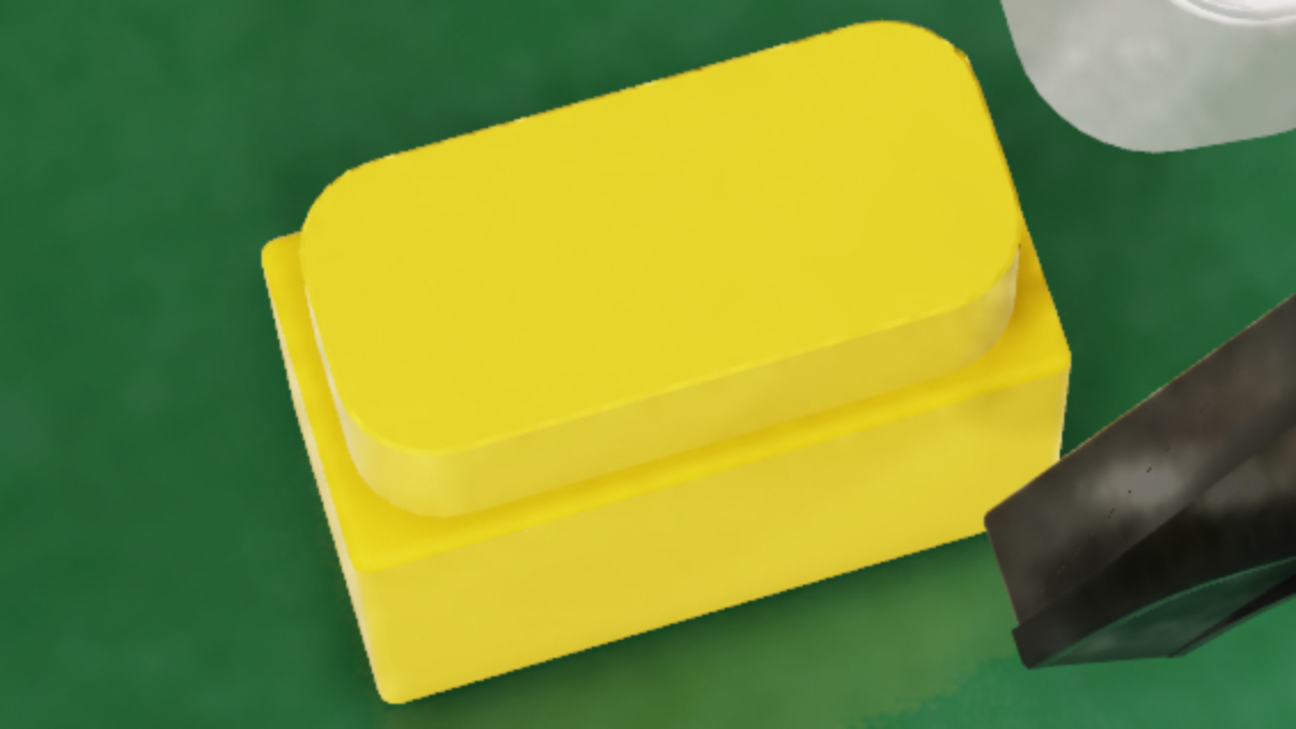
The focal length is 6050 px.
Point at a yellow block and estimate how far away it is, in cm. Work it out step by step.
Pixel: (659, 340)
Opposite edges: (309, 454), (1031, 242)
Apparent size = √((1031 − 309)² + (454 − 242)²) = 752 px
Real size ≈ 6.4 cm
Depth = focal length × real size / apparent size = 6050 × 6.4 / 752 = 51.5 cm
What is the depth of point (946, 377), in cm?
51.2
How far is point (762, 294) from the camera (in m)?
0.497
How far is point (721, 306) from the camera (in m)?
0.497
